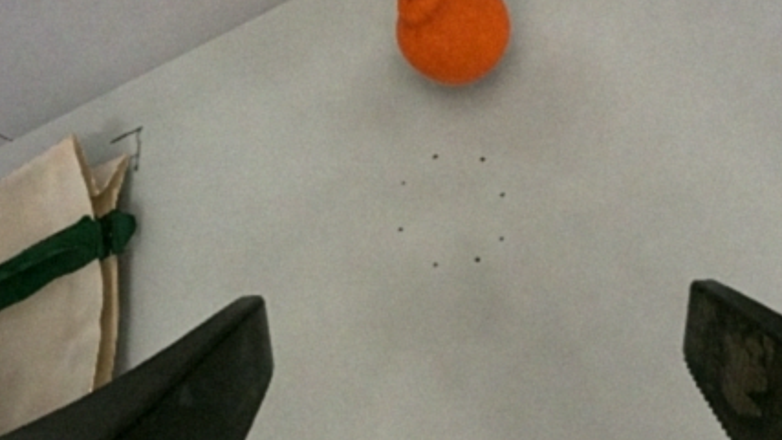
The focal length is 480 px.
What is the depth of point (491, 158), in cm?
33.9
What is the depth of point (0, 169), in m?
0.51
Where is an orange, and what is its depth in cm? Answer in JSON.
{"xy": [438, 44], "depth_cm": 31.5}
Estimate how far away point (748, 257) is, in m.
0.27
